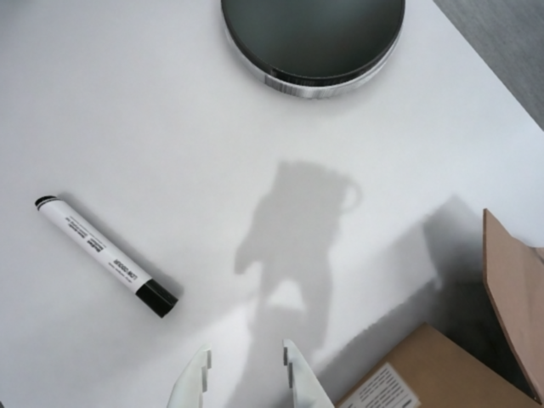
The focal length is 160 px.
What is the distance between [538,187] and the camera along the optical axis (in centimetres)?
16.6

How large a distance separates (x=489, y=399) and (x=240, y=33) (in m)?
0.314

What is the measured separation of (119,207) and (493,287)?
290 millimetres

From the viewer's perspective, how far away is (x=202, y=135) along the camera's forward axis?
16.1 centimetres

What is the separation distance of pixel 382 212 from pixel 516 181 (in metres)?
0.142

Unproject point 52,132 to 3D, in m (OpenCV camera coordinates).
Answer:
(-0.209, -0.068, 0.157)

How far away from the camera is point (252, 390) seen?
0.478 ft

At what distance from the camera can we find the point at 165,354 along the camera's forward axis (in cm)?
14.6

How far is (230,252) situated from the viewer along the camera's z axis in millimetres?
154

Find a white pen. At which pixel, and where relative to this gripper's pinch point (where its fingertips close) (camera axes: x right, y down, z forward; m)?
(124, 263), offset (-0.116, -0.036, 0.035)

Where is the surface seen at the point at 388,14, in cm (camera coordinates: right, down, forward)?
(10.8, -17.7, 15.4)

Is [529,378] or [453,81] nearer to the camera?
[529,378]

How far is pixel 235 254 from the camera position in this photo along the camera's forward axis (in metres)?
0.154

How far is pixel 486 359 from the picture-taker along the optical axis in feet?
0.502

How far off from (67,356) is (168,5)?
345 millimetres

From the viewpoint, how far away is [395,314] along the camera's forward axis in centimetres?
15.4

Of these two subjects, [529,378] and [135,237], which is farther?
[135,237]
